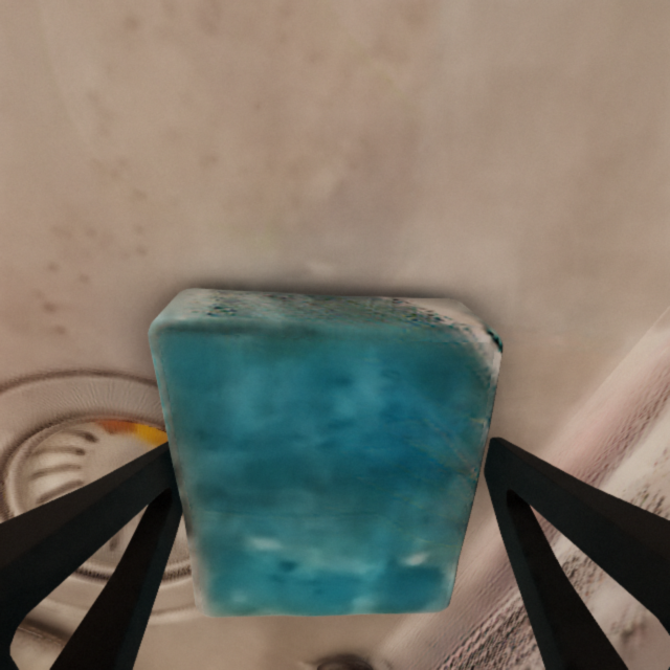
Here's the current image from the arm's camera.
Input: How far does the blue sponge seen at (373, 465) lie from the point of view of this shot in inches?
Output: 4 inches
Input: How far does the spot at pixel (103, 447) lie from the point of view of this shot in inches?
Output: 6 inches
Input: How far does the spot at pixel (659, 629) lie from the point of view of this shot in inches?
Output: 5 inches
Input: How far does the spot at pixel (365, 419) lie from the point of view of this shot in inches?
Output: 4 inches
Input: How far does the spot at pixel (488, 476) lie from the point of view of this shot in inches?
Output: 4 inches
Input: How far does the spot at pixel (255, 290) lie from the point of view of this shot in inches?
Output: 4 inches
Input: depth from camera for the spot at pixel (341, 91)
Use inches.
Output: 3 inches
